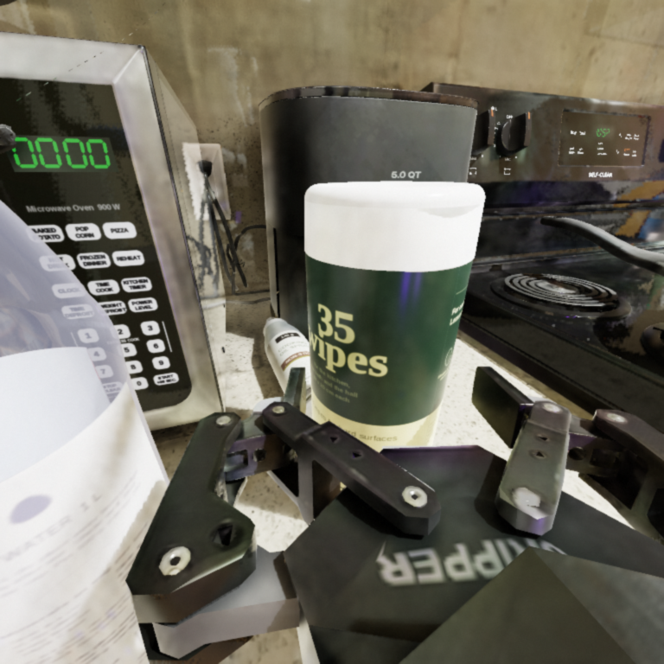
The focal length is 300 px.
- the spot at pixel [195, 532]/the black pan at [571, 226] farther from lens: The black pan at [571, 226].
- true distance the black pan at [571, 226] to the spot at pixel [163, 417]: 597 mm.
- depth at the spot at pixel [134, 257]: 193 mm.
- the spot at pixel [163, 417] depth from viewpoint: 253 mm.
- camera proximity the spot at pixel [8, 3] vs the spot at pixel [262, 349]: The spot at pixel [8, 3].
